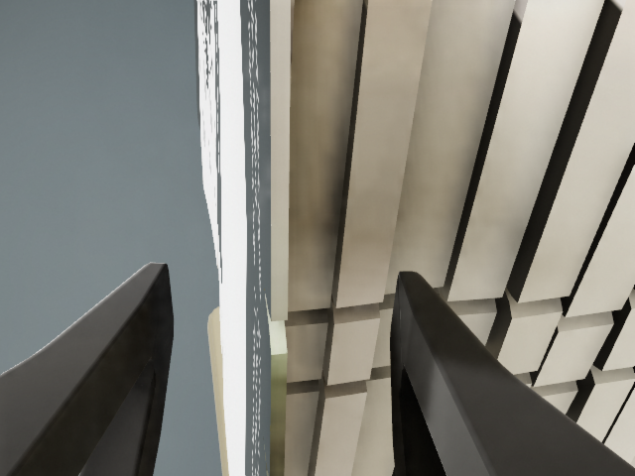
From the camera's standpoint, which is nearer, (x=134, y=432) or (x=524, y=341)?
(x=134, y=432)

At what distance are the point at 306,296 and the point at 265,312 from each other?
0.06 meters

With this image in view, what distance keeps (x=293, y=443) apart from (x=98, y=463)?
10.7 centimetres

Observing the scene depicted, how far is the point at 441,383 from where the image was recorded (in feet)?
0.27

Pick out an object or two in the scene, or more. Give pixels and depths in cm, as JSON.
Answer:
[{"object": "flattened cardboard box", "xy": [233, 176], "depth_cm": 17.8}]

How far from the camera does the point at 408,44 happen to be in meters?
0.12

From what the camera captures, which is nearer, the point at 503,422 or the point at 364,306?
the point at 503,422

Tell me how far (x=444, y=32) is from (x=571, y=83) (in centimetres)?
2.5

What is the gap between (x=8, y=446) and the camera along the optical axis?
0.06m

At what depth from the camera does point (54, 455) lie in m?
0.07

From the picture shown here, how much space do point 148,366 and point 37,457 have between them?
4.1cm

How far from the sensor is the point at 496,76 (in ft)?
0.43

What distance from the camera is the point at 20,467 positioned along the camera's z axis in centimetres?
6.2

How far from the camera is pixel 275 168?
8.2 centimetres

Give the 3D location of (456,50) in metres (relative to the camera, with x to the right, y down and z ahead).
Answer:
(0.023, -0.031, 0.125)

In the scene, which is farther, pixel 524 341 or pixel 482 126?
pixel 524 341

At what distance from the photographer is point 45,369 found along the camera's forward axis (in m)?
0.08

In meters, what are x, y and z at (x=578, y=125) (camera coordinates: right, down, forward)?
(0.044, -0.019, 0.129)
